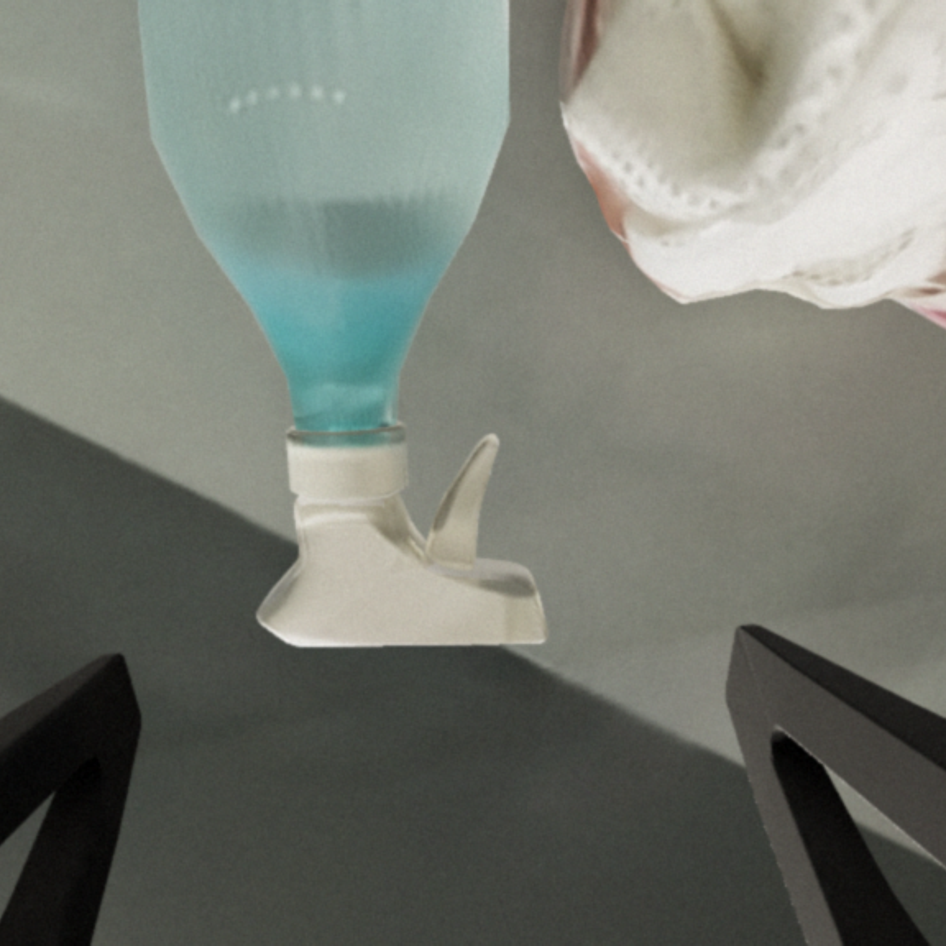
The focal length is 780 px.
**Question:** Along the gripper's forward direction, how far do the fingertips have left to the surface at (440, 590)? [centimeters]
**Answer:** Around 8.9 cm

**Question:** Could you tell me the side and height adjustment to line the gripper up with the surface at (679, 188)? [centimeters]
**Answer:** 8.4 cm right, 4.5 cm up

**Question:** Work out how far the surface at (263, 606) is from the camera's viewpoint. [centimeters]
**Answer:** Around 22.4 cm

**Question:** If the hand keeps moving straight where it points, how far until the fingertips are level with the surface at (679, 188)? [centimeters]
**Answer:** Around 17.4 cm

**Question:** Side offset from my fingertips to the surface at (263, 606)? [centimeters]
**Answer:** 4.4 cm left

